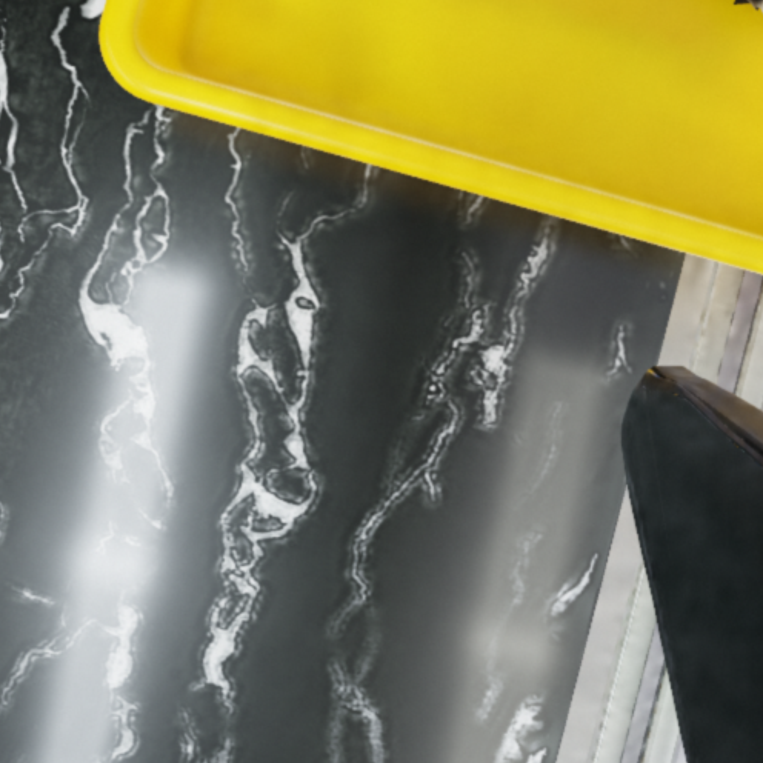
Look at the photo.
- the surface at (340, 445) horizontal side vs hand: right
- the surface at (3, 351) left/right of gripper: left
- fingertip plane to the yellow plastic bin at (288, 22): 24 cm
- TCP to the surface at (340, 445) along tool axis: 13 cm
